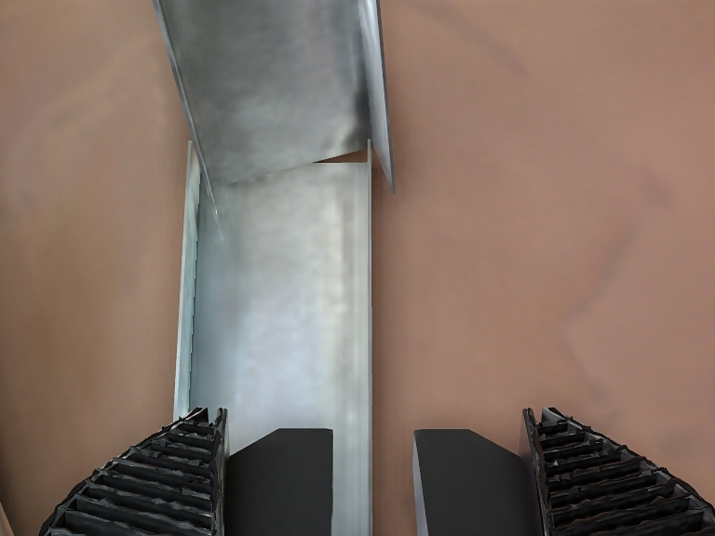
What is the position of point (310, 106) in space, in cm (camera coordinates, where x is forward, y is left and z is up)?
(20.9, 0.9, 3.0)

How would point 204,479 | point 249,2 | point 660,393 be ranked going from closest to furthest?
point 204,479 → point 249,2 → point 660,393

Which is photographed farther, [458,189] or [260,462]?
[458,189]

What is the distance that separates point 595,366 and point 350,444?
1.91 inches

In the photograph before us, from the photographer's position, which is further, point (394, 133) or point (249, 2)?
point (394, 133)

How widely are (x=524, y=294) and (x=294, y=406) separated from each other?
4.9 cm

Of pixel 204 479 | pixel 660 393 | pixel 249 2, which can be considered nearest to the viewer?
pixel 204 479

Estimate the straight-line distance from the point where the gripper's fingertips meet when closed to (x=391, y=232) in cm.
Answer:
5.3

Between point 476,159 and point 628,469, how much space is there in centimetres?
8.5

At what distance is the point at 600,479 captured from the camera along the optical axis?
0.157m

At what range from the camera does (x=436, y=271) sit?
0.712ft

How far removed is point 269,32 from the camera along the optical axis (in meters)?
0.193

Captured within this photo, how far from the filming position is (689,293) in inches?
8.52

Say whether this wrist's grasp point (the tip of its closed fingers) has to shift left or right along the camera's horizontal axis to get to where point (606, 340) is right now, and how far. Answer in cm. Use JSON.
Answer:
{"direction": "right", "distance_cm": 4.5}

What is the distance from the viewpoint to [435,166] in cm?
22.4

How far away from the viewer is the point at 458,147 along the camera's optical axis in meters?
0.225

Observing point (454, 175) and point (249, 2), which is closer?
point (249, 2)

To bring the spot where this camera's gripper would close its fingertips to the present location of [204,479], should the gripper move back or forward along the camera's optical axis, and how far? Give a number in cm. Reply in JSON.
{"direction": "back", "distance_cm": 2.8}

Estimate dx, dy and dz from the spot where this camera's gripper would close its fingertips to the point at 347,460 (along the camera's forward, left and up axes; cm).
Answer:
(2.2, 0.4, -0.5)

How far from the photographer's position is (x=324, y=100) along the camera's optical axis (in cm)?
20.9

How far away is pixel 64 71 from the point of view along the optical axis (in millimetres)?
229

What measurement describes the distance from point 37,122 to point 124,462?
94mm

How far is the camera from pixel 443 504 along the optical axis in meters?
0.158

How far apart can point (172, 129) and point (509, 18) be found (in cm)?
7.4

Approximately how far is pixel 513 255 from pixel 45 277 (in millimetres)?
90

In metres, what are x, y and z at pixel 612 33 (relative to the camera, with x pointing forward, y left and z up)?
(0.234, -0.053, 0.049)

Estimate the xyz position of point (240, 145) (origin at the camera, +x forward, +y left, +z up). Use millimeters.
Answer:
(212, 22, 23)
